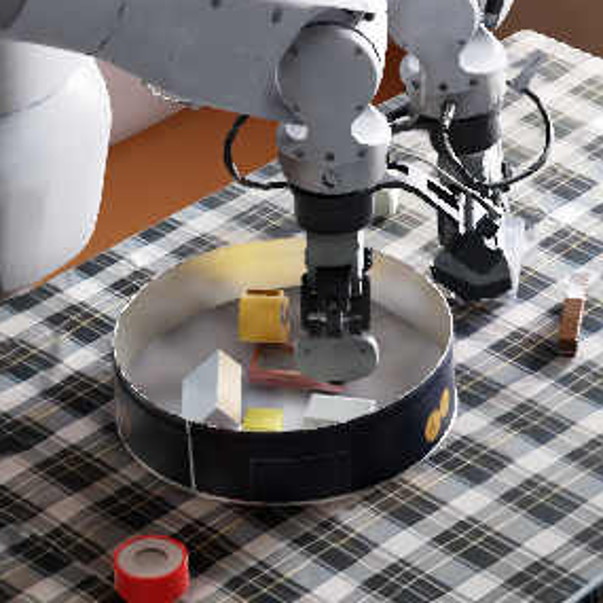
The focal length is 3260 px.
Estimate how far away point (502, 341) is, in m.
2.52
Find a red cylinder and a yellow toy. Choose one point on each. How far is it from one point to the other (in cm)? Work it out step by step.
Red cylinder: pixel (157, 576), depth ≈ 226.5 cm
Yellow toy: pixel (257, 324), depth ≈ 249.0 cm
Offset in the image plane ≈ 18.5 cm
Depth offset = 249.0 - 226.5 = 22.5 cm
Distance = √(offset in the image plane² + depth offset²) = √(18.5² + 22.5²) = 29.1 cm
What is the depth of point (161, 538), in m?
2.30
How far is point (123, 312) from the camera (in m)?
2.48
